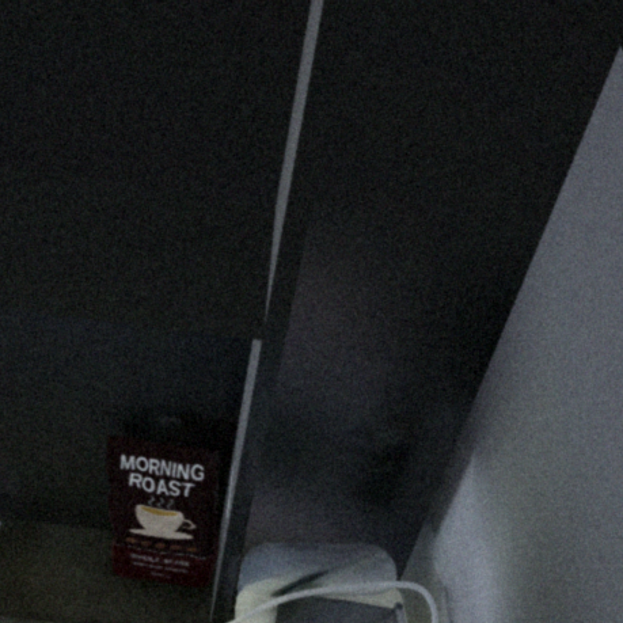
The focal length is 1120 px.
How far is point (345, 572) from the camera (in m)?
1.235
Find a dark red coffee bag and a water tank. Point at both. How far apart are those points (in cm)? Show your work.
Dark red coffee bag: pixel (158, 525), depth ≈ 133.7 cm
Water tank: pixel (272, 555), depth ≈ 123.9 cm
Offset across the image ≈ 13.3 cm
Depth offset = 133.7 - 123.9 = 9.8 cm
Distance = √(offset across the image² + depth offset²) = √(13.3² + 9.8²) = 16.5 cm
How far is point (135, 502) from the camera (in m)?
1.324
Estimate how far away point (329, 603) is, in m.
1.201
